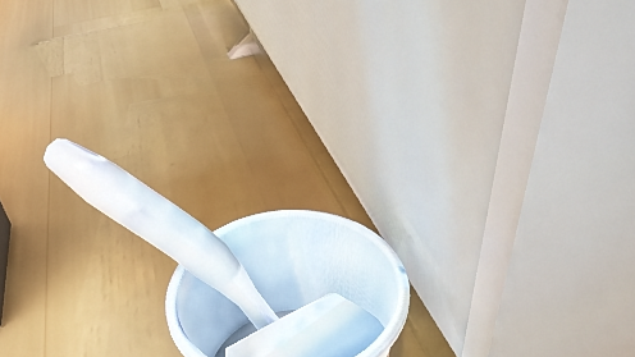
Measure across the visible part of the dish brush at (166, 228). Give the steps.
Real size ≈ 15.1 cm
Opposite edges: (51, 143), (267, 304)
Apparent size = √((267 - 51)² + (304 - 143)²) = 269 px
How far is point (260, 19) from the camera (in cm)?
61.1
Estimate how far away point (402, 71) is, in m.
0.304
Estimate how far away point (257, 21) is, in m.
0.625
